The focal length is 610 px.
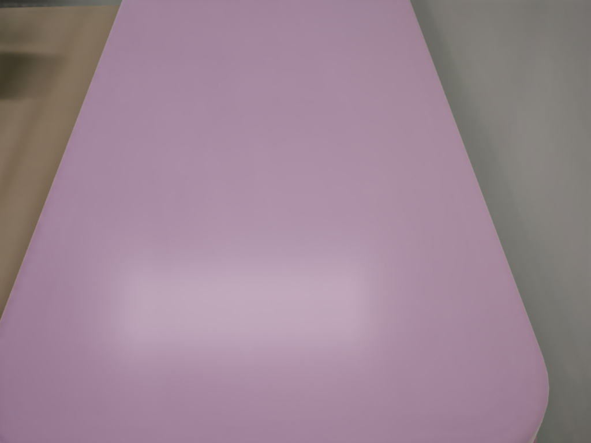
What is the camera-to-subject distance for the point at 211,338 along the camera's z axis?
0.319 feet

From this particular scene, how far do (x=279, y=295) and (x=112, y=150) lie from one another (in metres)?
0.054

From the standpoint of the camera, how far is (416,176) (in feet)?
0.411

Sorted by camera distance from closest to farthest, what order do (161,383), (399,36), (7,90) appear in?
1. (161,383)
2. (399,36)
3. (7,90)

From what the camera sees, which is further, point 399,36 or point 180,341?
point 399,36

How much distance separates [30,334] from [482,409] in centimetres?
7.1

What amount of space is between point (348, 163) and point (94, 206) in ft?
0.170

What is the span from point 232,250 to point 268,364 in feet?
0.082

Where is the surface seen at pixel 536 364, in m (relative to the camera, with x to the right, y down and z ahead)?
(0.037, 0.022, 0.094)

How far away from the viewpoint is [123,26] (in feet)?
0.565

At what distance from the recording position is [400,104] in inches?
5.66

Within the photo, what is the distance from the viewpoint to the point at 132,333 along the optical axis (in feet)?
0.321

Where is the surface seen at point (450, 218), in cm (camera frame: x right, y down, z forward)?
(3.0, 0.0, 11.6)

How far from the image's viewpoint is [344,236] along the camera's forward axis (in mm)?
113

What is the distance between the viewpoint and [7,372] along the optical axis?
3.66 inches

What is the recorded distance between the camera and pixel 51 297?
0.338ft

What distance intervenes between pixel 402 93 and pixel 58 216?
83mm

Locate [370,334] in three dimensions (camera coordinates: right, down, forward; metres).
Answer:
(0.012, 0.018, 0.098)

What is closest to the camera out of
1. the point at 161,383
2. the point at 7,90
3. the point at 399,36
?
the point at 161,383

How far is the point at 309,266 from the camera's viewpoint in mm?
108

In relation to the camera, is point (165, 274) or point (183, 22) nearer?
point (165, 274)

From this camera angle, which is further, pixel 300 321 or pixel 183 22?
pixel 183 22

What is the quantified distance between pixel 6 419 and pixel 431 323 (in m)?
0.066
